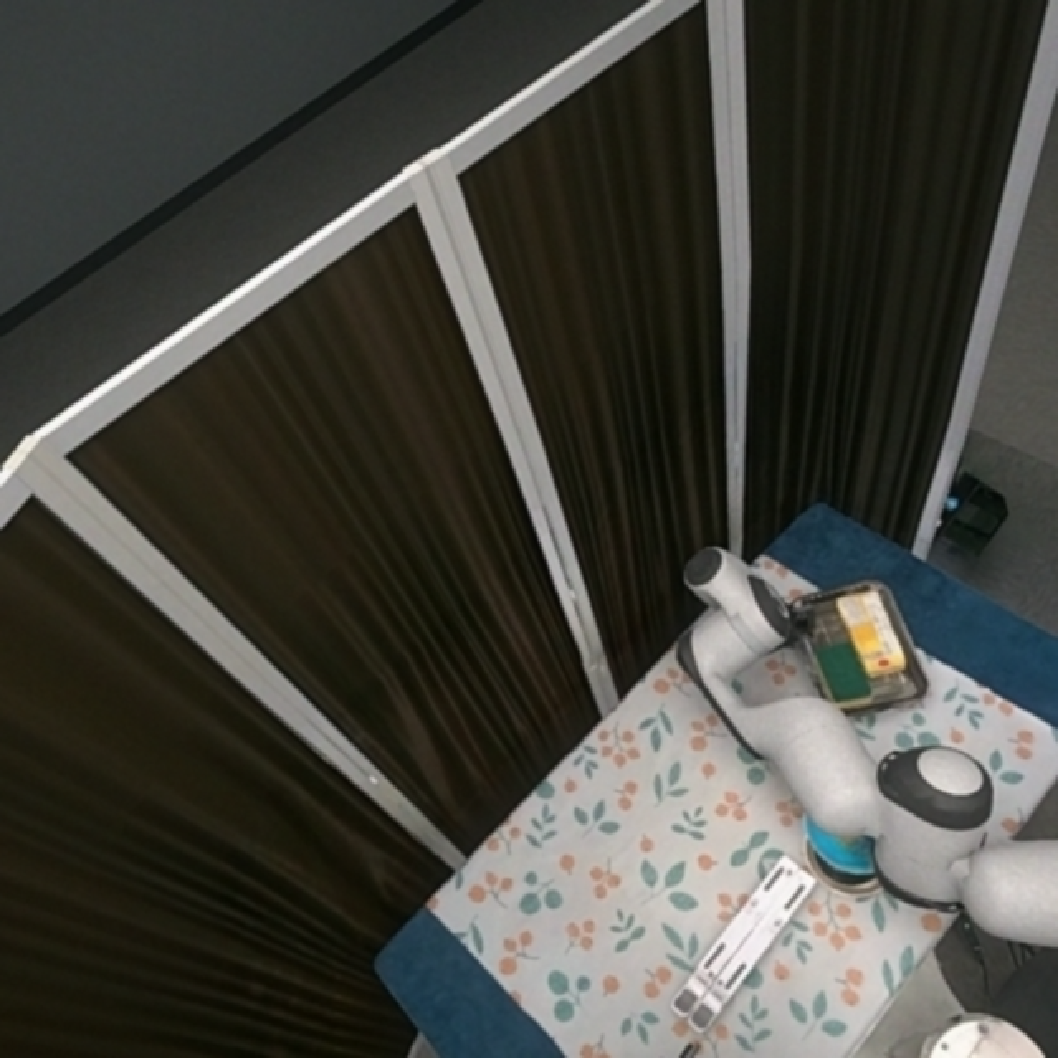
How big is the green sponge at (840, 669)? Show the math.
True size ~ 11.0 cm
Endpoints: (831, 646), (854, 705)
Size in pixels = sqrt((854 - 831)**2 + (705 - 646)**2) = 63 px
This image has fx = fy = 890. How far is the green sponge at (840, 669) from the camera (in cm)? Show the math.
Distance = focal length * true size / size in pixels = 890 * 11.0 / 63 = 155.4 cm
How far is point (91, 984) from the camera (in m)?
1.052
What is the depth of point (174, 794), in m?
1.099
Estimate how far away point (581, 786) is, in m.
1.562
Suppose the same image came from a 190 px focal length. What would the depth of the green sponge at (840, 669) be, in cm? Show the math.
Distance = focal length * true size / size in pixels = 190 * 11.0 / 63 = 33.2 cm
